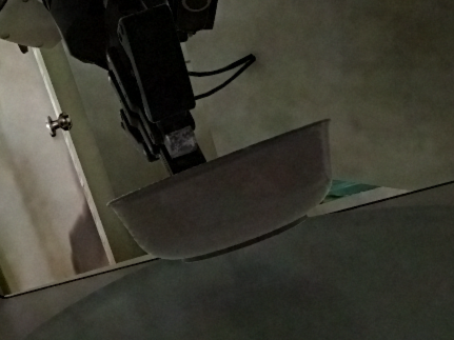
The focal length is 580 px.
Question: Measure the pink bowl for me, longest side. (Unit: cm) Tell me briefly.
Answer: About 9.5cm.

